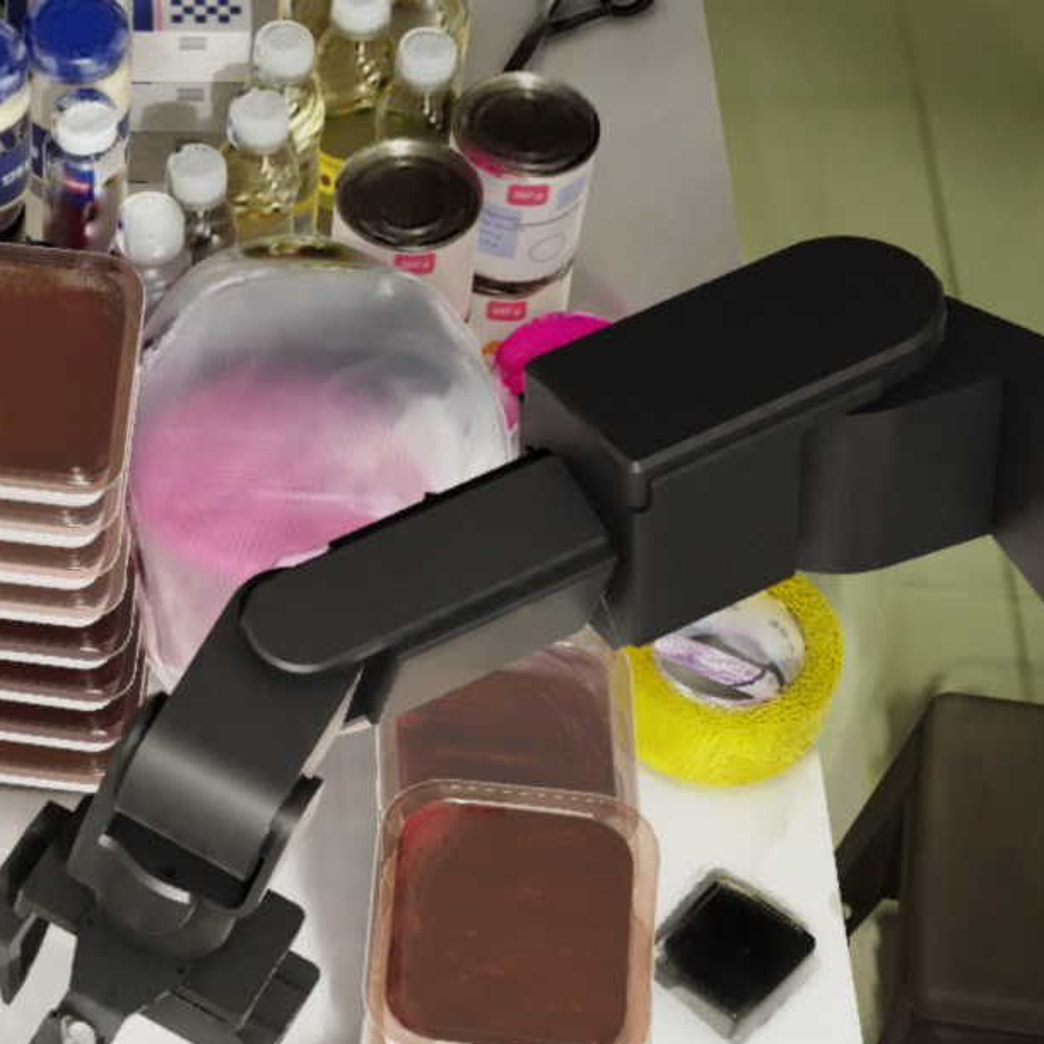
Tell me the width of the small black square block in the real world. Measure in feet. -> 0.2 ft
Give me the depth of the small black square block. Measure in feet. -> 6.4 ft
